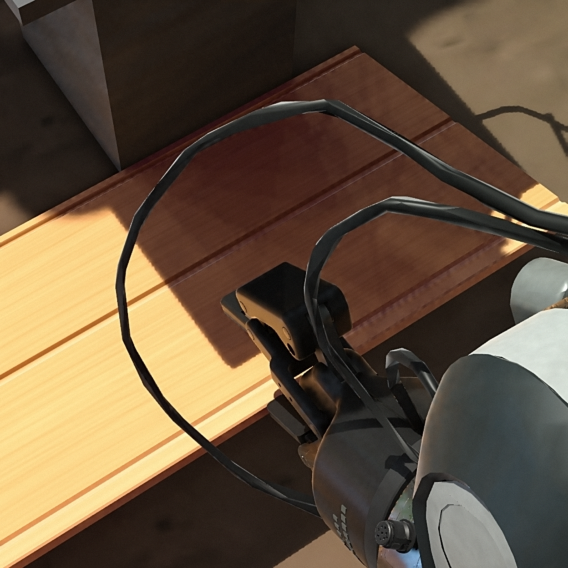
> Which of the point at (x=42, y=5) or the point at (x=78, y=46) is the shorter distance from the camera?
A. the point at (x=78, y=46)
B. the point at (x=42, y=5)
B
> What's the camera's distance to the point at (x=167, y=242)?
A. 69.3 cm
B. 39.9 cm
A
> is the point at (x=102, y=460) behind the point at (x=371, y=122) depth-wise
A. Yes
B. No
A
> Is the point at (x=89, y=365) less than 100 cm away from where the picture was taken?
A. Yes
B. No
A
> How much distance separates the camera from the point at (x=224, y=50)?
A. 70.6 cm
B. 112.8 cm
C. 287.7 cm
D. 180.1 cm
A
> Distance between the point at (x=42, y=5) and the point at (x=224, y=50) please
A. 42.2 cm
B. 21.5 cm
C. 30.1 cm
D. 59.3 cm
B
